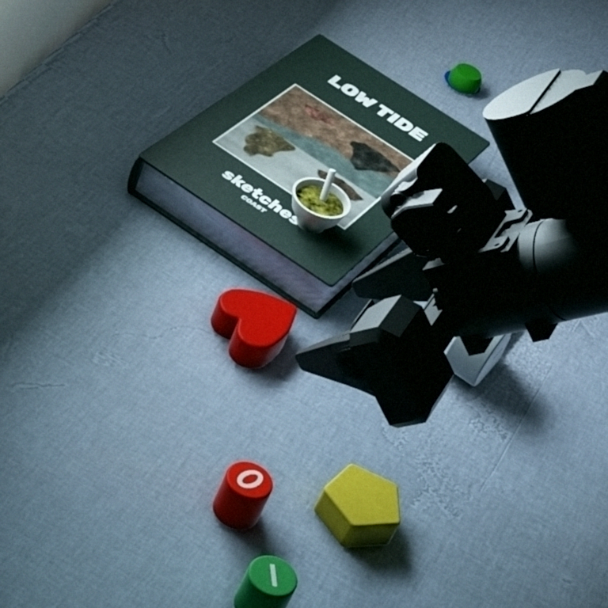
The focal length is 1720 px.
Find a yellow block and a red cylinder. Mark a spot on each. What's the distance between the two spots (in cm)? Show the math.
Yellow block: at (360, 499), depth ≈ 101.2 cm
Red cylinder: at (251, 495), depth ≈ 97.4 cm
Difference across the image ≈ 6.3 cm
Depth difference = 101.2 - 97.4 = 3.8 cm
Distance = sqrt(difference across the image^2 + depth difference^2) = sqrt(6.3^2 + 3.8^2) = 7.4 cm
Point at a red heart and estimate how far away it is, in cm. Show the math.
Position in the image: (236, 321)
Edges: (212, 313), (284, 342)
Size in the image = sqrt((284 - 212)^2 + (342 - 313)^2) = 78 px
True size ≈ 5.0 cm
Depth = focal length * true size / size in the image = 1720 * 5.0 / 78 = 110.3 cm
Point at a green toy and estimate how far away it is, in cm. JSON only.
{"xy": [464, 74], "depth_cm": 140.5}
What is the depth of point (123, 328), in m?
1.083
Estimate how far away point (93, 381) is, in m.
1.041
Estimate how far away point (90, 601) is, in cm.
92.2
